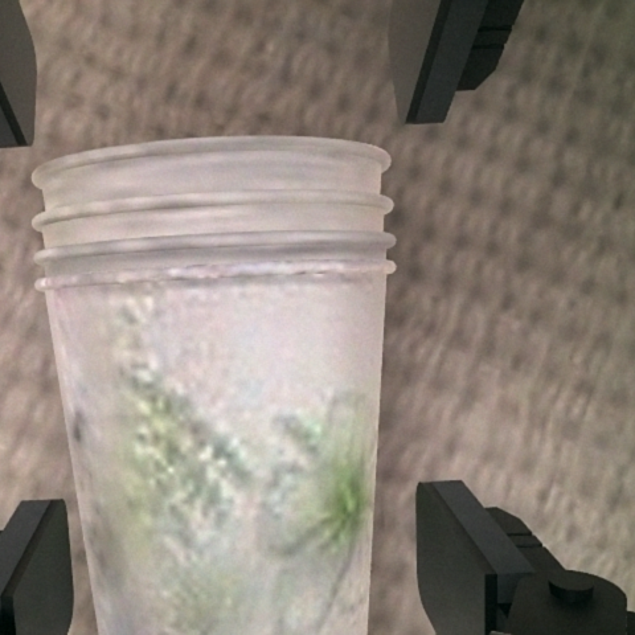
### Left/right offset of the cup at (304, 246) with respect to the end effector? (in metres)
Something like 0.010 m right.

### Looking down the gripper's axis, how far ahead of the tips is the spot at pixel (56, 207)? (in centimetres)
I'd say 2.3 cm.

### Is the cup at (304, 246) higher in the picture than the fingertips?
Yes.

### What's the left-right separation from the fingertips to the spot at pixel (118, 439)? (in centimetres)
It's 2.2 cm left.

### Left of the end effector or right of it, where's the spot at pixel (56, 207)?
I'm going with left.

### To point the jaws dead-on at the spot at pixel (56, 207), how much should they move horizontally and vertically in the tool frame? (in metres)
The gripper should go 0.034 m left and 0.056 m up.

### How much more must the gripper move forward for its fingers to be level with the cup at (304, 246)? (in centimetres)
Something like 0.7 cm.

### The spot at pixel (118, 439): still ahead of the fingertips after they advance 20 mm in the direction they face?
no

